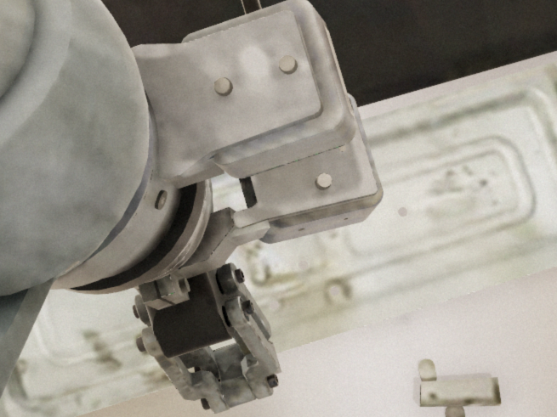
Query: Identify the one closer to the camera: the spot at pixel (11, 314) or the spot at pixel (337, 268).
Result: The spot at pixel (11, 314).
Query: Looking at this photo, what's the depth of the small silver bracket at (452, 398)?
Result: Roughly 910 mm.
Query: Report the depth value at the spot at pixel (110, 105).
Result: Roughly 608 mm.
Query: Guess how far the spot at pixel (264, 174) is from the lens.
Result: Roughly 772 mm.
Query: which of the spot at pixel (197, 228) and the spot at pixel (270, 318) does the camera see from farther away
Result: The spot at pixel (270, 318).
